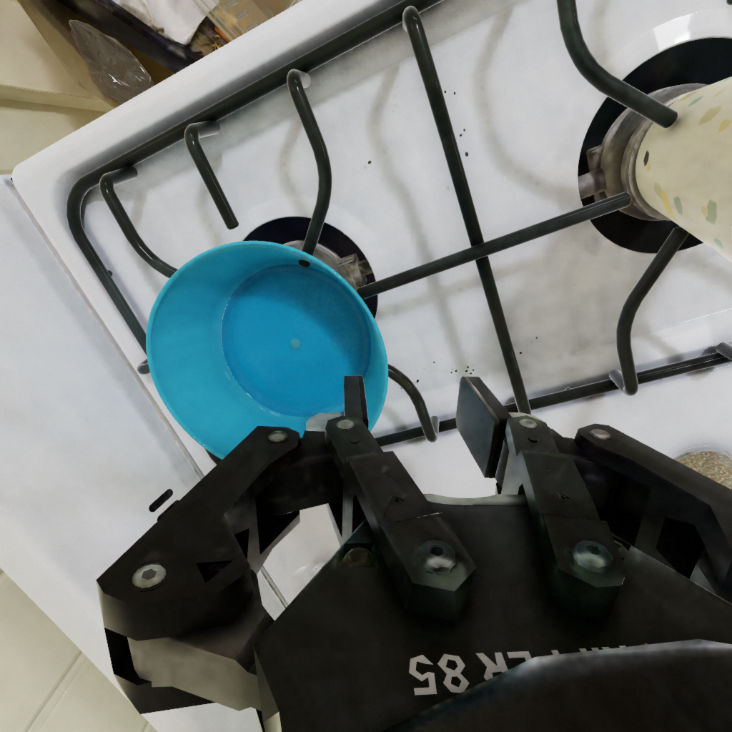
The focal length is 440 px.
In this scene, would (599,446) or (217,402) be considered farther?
(217,402)

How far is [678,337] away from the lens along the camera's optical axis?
0.883ft

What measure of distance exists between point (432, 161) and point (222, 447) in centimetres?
20.0

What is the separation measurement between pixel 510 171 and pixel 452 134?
61 mm

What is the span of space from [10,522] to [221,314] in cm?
16.6

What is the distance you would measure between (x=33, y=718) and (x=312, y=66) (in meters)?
0.414

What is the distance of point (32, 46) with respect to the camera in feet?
1.408

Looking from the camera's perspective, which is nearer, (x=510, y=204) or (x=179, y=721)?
(x=510, y=204)

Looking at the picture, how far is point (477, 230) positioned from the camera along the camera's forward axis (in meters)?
0.221

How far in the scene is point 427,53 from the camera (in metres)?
0.186

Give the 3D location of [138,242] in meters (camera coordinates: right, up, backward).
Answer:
(-0.126, 0.068, -0.242)

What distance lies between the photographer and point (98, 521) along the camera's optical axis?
0.281 meters

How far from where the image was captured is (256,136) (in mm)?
259

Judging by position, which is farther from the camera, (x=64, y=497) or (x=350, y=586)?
(x=64, y=497)

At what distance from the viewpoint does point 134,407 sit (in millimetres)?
307

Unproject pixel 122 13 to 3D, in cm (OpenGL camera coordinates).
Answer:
(-17.9, 26.0, -32.3)

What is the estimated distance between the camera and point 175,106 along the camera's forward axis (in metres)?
0.235
